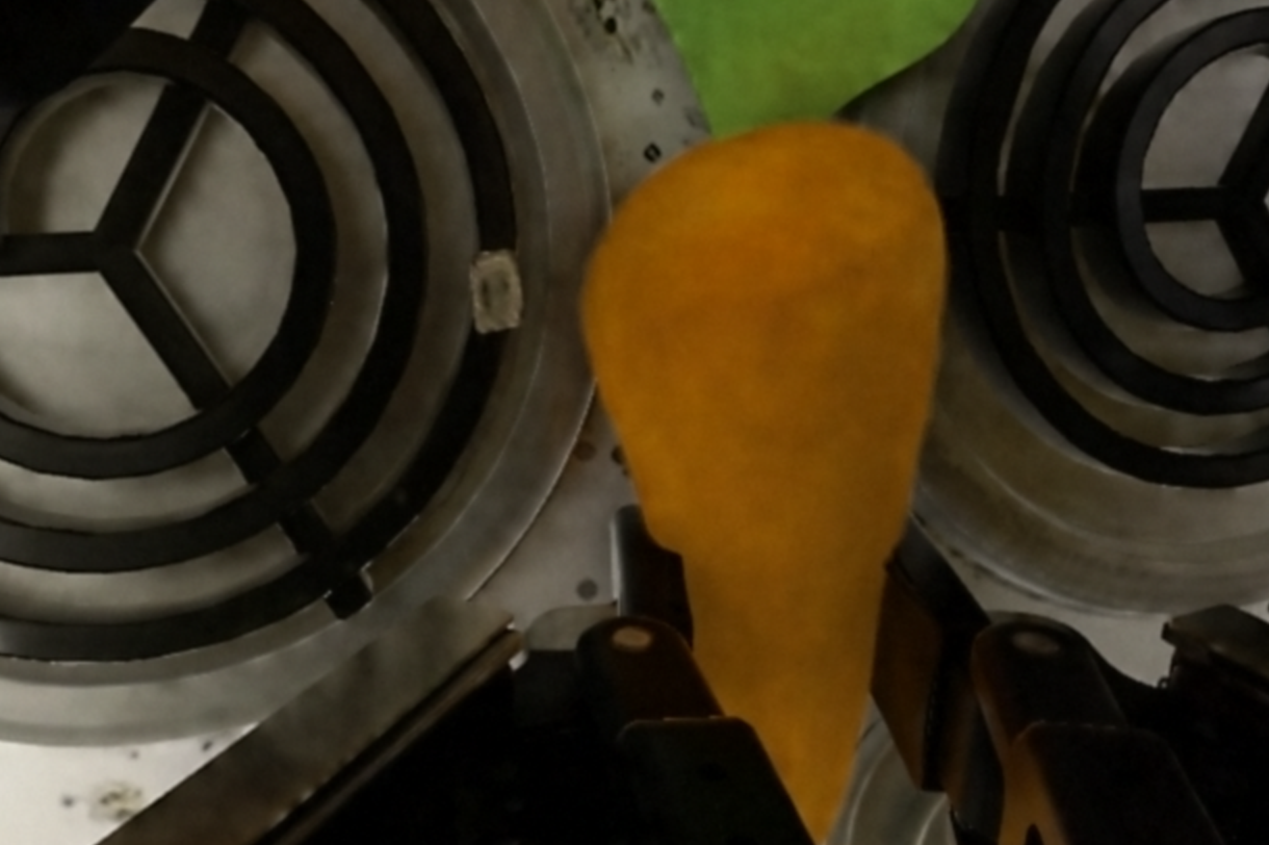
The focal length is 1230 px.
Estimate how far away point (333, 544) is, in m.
0.157
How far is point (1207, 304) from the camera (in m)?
0.182
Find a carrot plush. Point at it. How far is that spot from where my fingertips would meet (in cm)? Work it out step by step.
Where the fingertips would meet: at (760, 563), depth: about 17.3 cm
Carrot plush: at (724, 309), depth: about 13.9 cm
Forward = object depth - fingertip depth = 13.9 - 17.3 = -3.4 cm
Right of the fingertips: about -0.9 cm
Down from the fingertips: about -3.3 cm
Straight-line distance = sqrt(forward^2 + right^2 + down^2) = sqrt((-3.4)^2 + (-0.9)^2 + (-3.3)^2) = 4.8 cm
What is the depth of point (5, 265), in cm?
15.2
